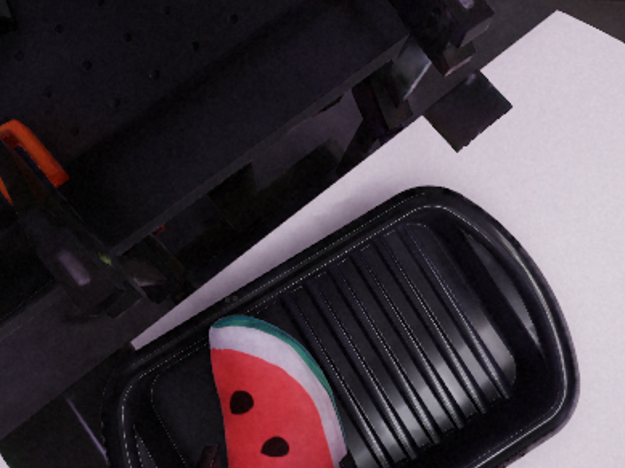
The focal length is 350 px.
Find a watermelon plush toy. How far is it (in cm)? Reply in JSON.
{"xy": [301, 430], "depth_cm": 14.0}
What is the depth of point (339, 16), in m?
0.199
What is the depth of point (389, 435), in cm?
21.2
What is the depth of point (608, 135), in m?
0.231
